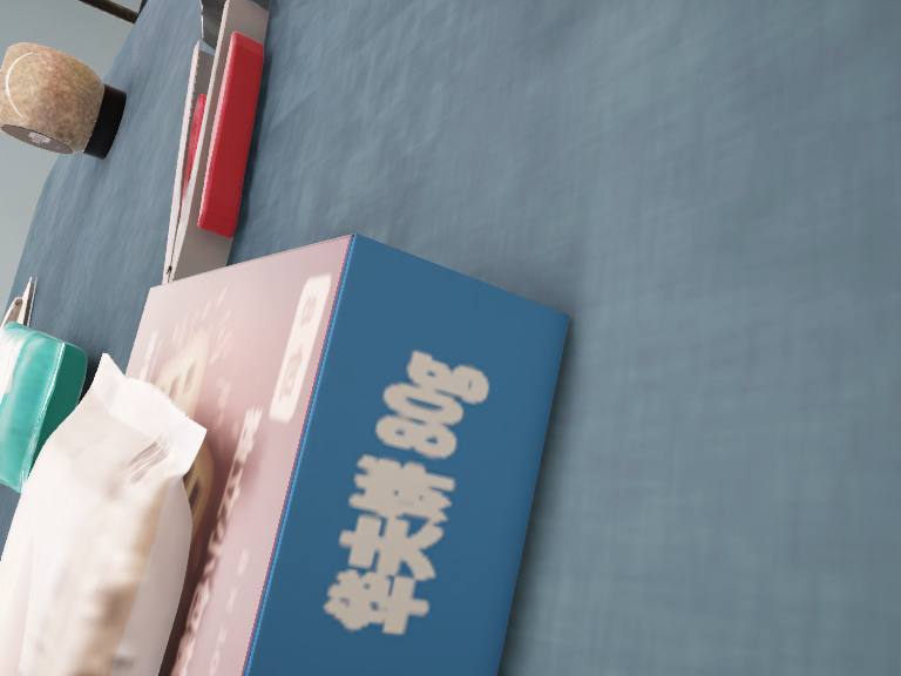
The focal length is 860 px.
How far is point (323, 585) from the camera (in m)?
0.134
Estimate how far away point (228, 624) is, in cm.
13.6
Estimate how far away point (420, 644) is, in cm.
14.3
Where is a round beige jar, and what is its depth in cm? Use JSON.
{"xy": [34, 93], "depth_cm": 70.7}
